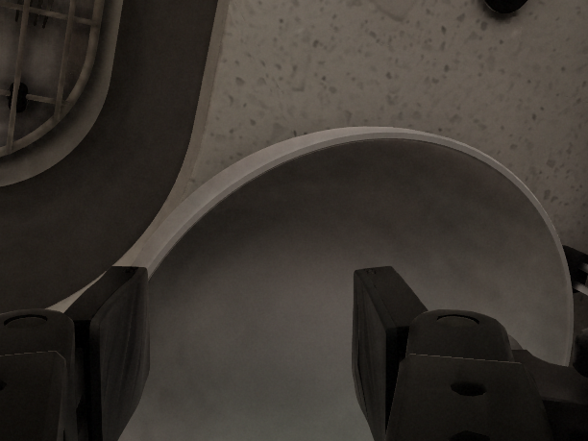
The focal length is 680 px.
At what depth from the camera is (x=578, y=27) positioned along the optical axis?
1.011 feet

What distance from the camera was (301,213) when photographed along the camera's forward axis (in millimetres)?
272

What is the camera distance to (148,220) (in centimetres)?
28.7

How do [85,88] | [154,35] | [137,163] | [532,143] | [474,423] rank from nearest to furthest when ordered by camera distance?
[474,423] < [532,143] < [137,163] < [154,35] < [85,88]

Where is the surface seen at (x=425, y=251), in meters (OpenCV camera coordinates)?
(0.057, 0.013, 0.295)

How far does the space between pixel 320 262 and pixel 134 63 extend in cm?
19.9

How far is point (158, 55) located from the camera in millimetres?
351

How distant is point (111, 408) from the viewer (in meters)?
0.100

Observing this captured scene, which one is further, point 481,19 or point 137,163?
point 137,163

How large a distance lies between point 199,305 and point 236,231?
33 mm

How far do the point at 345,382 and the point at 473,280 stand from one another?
0.073 meters

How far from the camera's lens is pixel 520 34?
0.298 meters

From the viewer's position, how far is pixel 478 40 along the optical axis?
0.291 metres

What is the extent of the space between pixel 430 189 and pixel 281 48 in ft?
0.268

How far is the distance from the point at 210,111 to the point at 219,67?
1.7 cm

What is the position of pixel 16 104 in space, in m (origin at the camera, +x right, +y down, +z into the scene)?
(-0.177, -0.074, 0.426)

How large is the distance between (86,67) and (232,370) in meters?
0.248

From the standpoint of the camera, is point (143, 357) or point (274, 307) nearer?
point (143, 357)

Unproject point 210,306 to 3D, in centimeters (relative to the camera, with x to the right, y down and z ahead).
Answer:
(-3.3, 3.4, 27.0)

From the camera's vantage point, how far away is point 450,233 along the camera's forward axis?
0.946 ft

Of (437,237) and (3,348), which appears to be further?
(437,237)

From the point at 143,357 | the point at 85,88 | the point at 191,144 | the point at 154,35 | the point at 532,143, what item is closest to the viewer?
the point at 143,357

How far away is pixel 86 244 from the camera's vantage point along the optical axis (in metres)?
0.317
